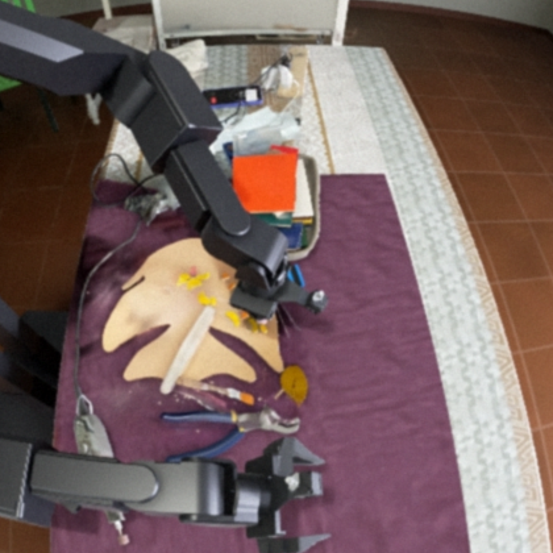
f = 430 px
> Which lies at a shorter distance from the camera: the square orange tile at (274, 173) or the blue handled pliers at (258, 421)?
the blue handled pliers
> Under 0.4 m from the camera, the long flat whitish strip at (169, 385)?
no
> Find the depth of the patterned rag at (166, 194).
0.864 m
> Need depth of the spot at pixel (208, 437) from the camera.
0.657 m
> camera to the spot at pixel (213, 117) distance pls
0.579 m
> Of the two, the spot at pixel (427, 365) and the spot at pixel (333, 20), which is closest to the camera?
the spot at pixel (427, 365)
